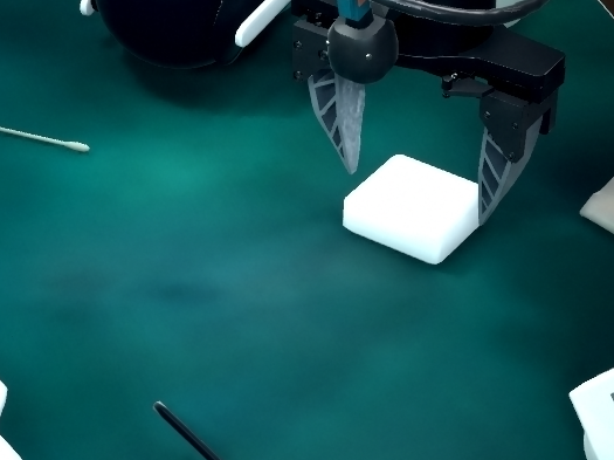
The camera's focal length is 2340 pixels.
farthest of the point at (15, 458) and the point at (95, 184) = the point at (95, 184)
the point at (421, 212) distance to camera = 1.171 metres
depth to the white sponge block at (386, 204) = 1.176 metres
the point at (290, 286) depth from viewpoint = 1.155 metres
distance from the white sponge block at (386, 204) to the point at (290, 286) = 0.066 metres
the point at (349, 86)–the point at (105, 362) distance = 0.191 metres
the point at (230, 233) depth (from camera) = 1.189 metres
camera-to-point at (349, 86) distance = 1.173 metres
